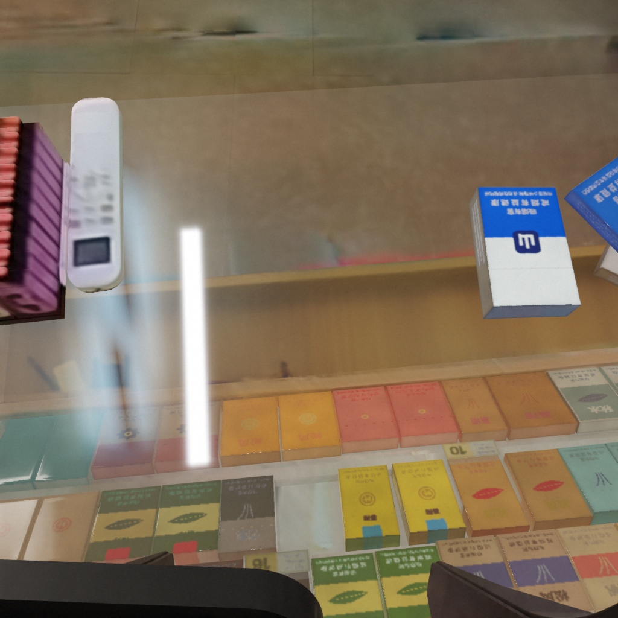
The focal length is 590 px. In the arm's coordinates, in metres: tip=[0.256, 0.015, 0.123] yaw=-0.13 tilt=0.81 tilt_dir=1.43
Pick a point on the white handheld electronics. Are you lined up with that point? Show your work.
White handheld electronics: at (88, 270)
Where the gripper would land if lowered straight down: (298, 549)
Gap right in the image ≈ -0.140 m
Gap up in the image ≈ 0.158 m
Image right, in the arm's axes = (cos(yaw), sin(yaw)) = (cos(-0.13), sin(-0.13)) = (0.992, -0.130)
Image up, in the arm's axes = (-sin(yaw), cos(yaw)) = (0.130, 0.992)
Move = gap right * image right + gap up * image up = -0.140 * (0.992, -0.130) + 0.158 * (0.130, 0.992) = (-0.118, 0.175) m
Target = tip + move = (0.256, 0.015) + (-0.118, 0.175) = (0.138, 0.190) m
Length of the move = sqrt((-0.118)^2 + 0.175^2) = 0.211 m
Lined up (within 0.02 m)? 0.211 >= 0.02, so no
